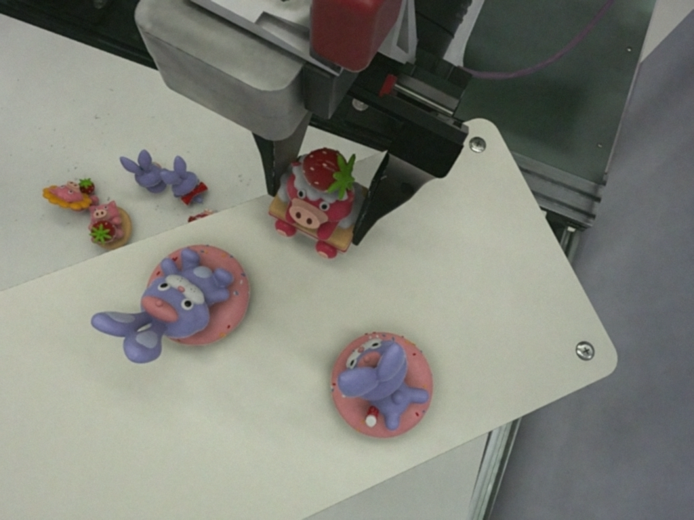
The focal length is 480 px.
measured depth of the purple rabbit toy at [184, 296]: 26.5 centimetres.
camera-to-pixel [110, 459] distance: 28.7 centimetres.
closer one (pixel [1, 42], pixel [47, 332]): Pixel [47, 332].
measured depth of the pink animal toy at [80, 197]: 64.5 centimetres.
